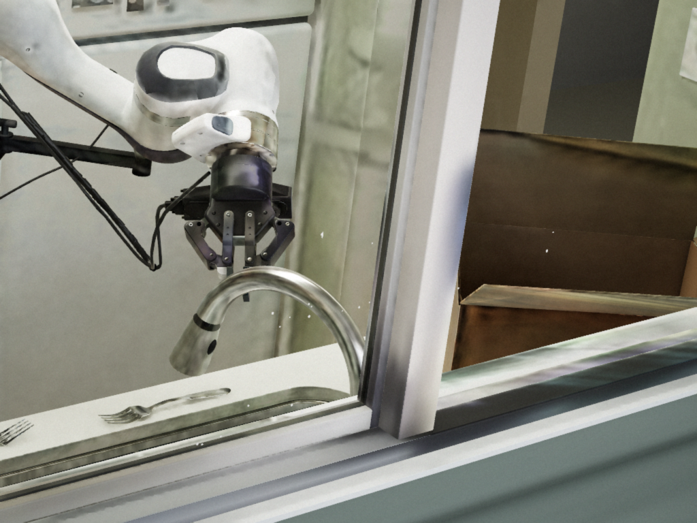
**Question:** Estimate the distance from the camera to the steel fork @ <140, 410>.
**Answer:** 244 centimeters

**Question:** Find the depth of the surface at <227, 262>.
**Answer:** 214 centimeters

**Question:** What's the distance from my viewpoint to the surface at <273, 88>?
**Answer:** 224 centimeters

**Question:** Tell me how far it is between the surface at <273, 88> and the steel fork @ <140, 410>.
**Answer:** 49 centimeters

